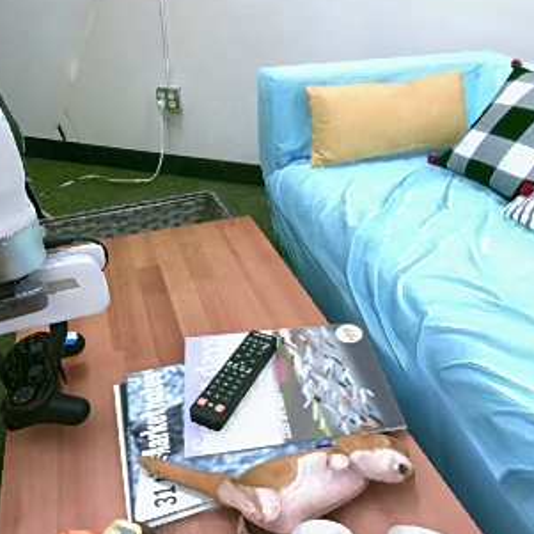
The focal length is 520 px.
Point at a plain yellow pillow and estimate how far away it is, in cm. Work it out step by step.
Location: (430, 100)
Edge pixels: (383, 83), (390, 153)
Span in pixels = sqrt((390 - 383)^2 + (153 - 83)^2) = 70 px
True span ≈ 19.9 cm
Distance from the camera = focal length * true span / span in pixels = 520 * 19.9 / 70 = 147.8 cm
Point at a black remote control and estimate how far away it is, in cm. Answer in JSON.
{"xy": [226, 394], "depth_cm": 63.1}
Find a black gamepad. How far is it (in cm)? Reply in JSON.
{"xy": [39, 401], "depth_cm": 57.5}
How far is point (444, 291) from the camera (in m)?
0.94
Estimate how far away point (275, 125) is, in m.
1.47
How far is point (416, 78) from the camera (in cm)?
152.7
